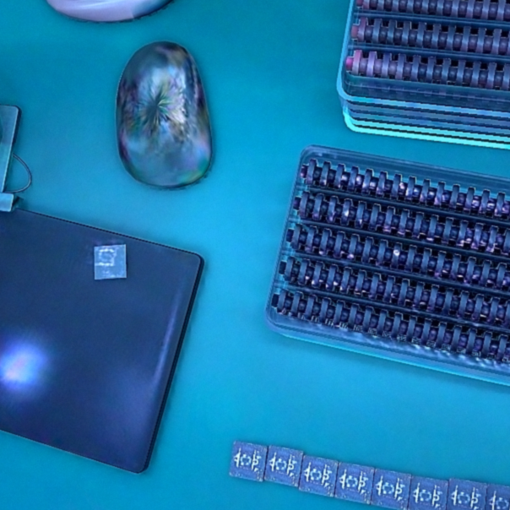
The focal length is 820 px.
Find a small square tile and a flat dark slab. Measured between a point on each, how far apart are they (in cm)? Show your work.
Small square tile: pixel (104, 257), depth ~ 93.7 cm
Flat dark slab: pixel (13, 308), depth ~ 95.3 cm
Difference across the image ~ 12.4 cm
Depth difference = 95.3 - 93.7 = 1.6 cm
Straight-line distance = sqrt(difference across the image**2 + depth difference**2) = sqrt(12.4**2 + 1.6**2) = 12.5 cm
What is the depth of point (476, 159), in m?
0.896
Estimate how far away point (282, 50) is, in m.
0.952
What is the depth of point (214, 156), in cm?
95.1
